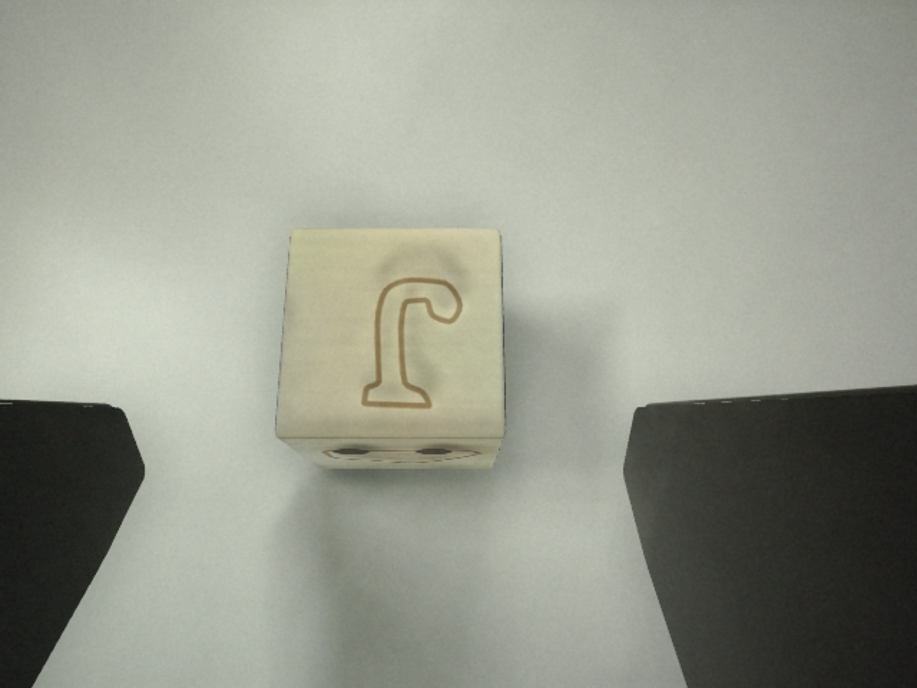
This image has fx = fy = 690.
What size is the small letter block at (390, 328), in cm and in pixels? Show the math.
Actual span: about 3.6 cm
Edges: (390, 228), (390, 468)
Span in pixels = 468 - 228 = 240 px
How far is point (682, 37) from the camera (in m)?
0.14
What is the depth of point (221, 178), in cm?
13.0
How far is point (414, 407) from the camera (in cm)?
8.7
